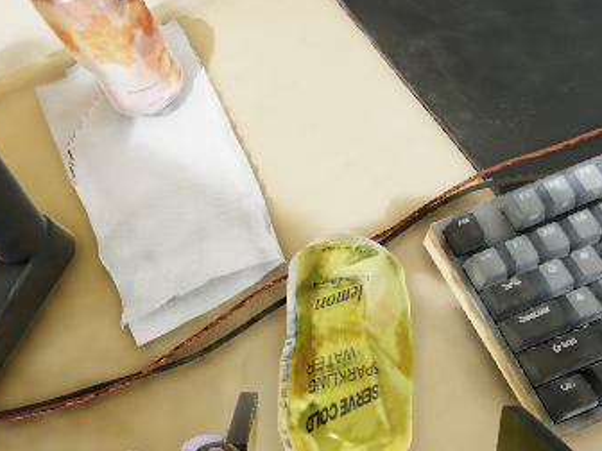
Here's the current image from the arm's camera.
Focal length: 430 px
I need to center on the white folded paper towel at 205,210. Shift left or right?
Left.
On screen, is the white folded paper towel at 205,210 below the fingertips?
No.
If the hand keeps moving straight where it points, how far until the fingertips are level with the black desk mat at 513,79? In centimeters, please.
Approx. 19.7 cm.
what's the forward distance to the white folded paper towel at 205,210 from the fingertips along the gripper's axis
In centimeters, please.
Approx. 15.6 cm.
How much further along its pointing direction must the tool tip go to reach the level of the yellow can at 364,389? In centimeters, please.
Approx. 2.8 cm.
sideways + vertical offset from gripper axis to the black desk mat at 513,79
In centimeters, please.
Right by 13.6 cm / up by 17.3 cm.
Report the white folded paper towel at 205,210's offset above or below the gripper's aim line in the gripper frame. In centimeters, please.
Up by 7.4 cm.
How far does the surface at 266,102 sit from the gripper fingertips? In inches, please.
Approx. 11.2 in.
